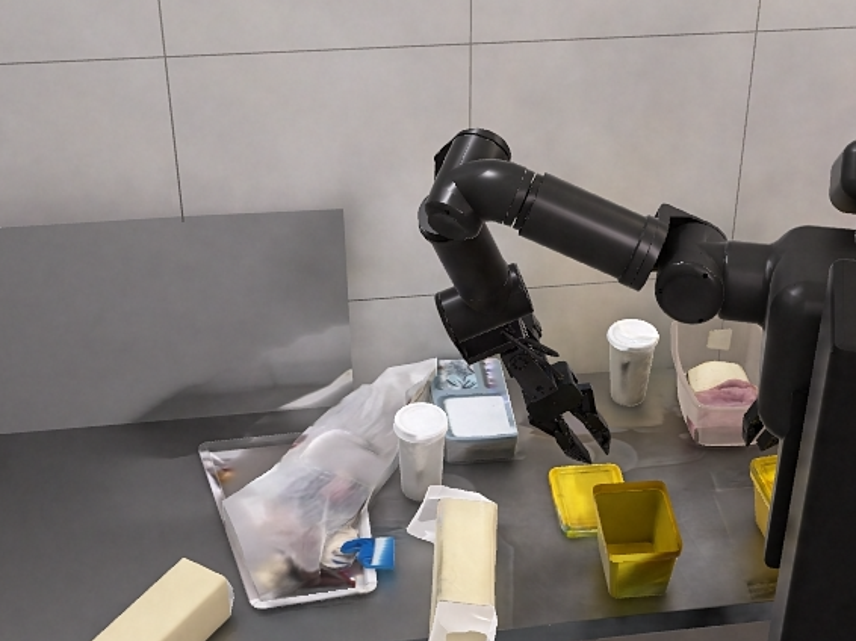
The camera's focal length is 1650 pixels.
[request] Teleop here, how wide is the yellow tub seen at (635, 540) so I can set the jaws?
[reply] Around 0.12 m, I'd say.
[request] Along the viewing direction, how far away is the yellow tub seen at (635, 540)?
[reply] I'd estimate 2.51 m.
[request] Measure the yellow tub seen at (635, 540) for me, longest side.
[reply] It's 0.17 m long.
